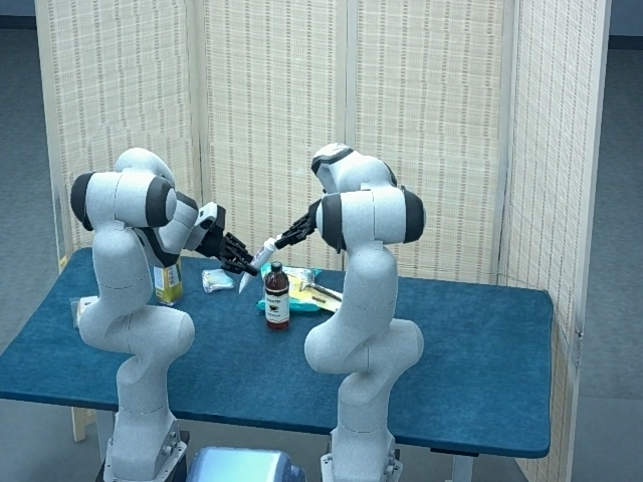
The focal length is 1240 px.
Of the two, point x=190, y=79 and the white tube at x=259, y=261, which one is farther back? Point x=190, y=79 is the farther one.
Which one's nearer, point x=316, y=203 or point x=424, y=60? That's point x=316, y=203.
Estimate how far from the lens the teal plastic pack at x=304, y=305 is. The camera is 3.38 m from the teal plastic pack at x=304, y=305.
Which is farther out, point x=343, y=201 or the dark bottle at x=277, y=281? The dark bottle at x=277, y=281 is further.
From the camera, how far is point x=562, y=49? 3.13 m or so.
